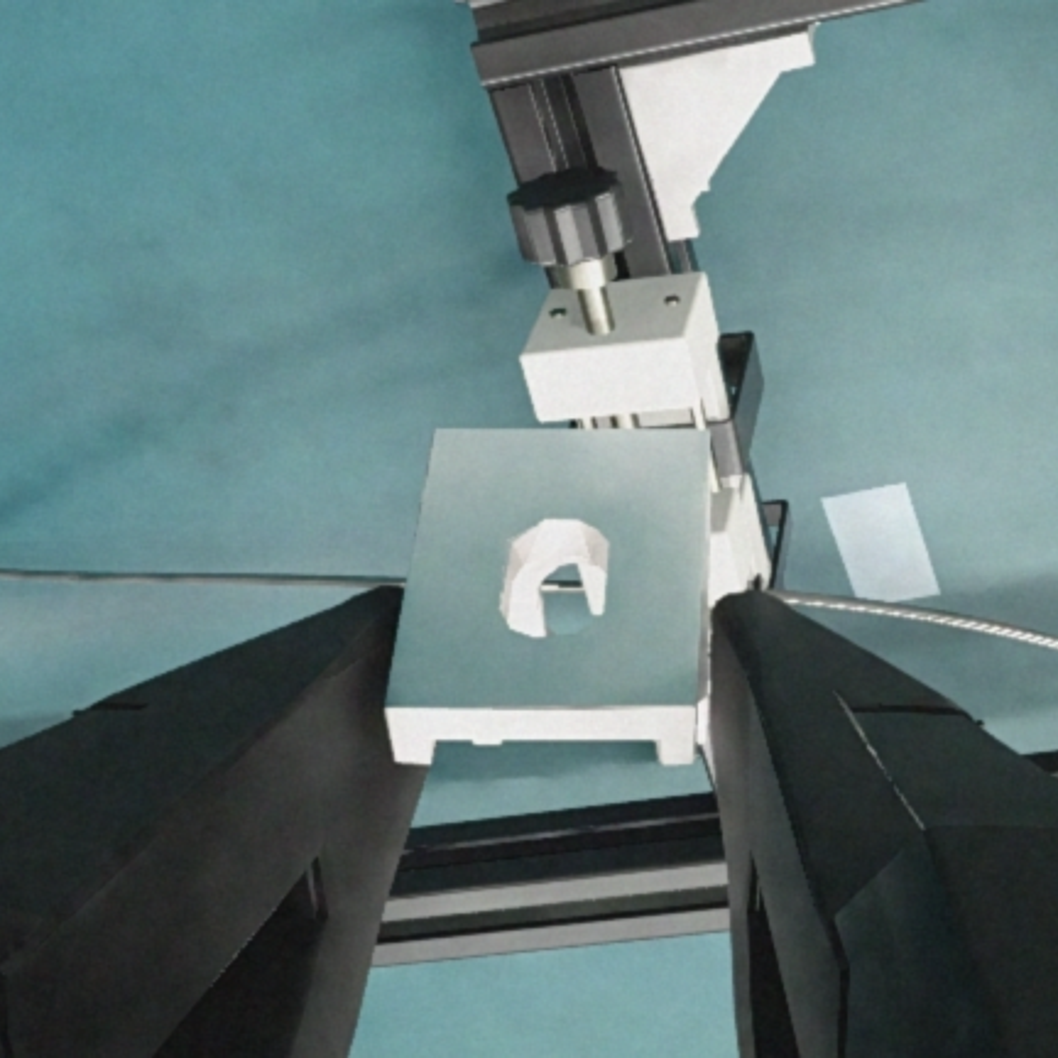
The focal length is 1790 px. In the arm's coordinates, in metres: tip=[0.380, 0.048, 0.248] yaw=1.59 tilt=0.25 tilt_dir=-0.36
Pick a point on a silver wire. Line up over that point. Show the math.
Silver wire: pixel (1002, 630)
Where the gripper would land: (740, 15)
Error right in the image: about 0.043 m
Error up in the image: about -0.089 m
Image right, in the arm's axes = (cos(yaw), sin(yaw)) = (cos(1.59), sin(1.59)) = (-0.019, 1.000)
Image up, in the arm's axes = (-sin(yaw), cos(yaw)) = (-1.000, -0.019)
Move = error right * image right + error up * image up = 0.043 * (-0.019, 1.000) + (-0.089) * (-1.000, -0.019) = (0.088, 0.045) m
Target = tip + move = (0.380, 0.048) + (0.088, 0.045) = (0.468, 0.093) m
Distance to move = sqrt(0.088^2 + 0.045^2) = 0.099 m
Lined up to begin with (within 0.02 m)? 0.099 >= 0.02, so no
